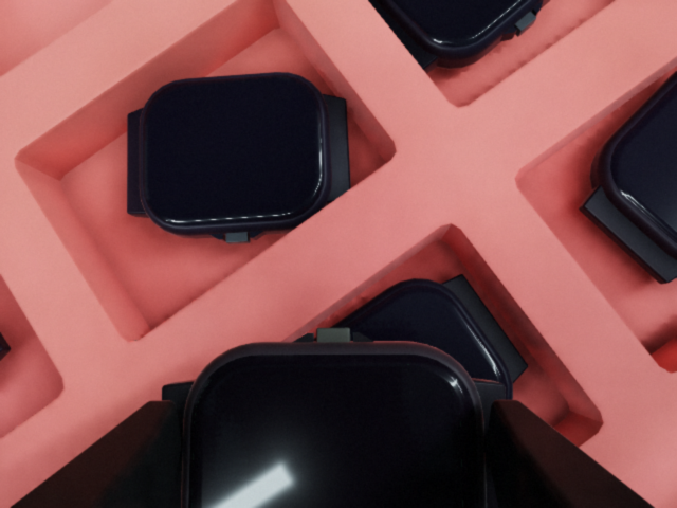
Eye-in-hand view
**Question:** Distance of pixel (129, 61) from the lens?
**Answer:** Looks like 150 millimetres.

**Question:** Depth to pixel (326, 219), please.
**Answer:** It's roughly 141 millimetres from the lens.

**Question:** Is pixel (628, 280) nearer to the camera than pixel (543, 325), or the other way round?
**Answer:** Pixel (543, 325) is the nearer one.

**Question:** The black watch at (235, 127) and pixel (129, 61): distance?
**Answer:** It comes to 32 millimetres.

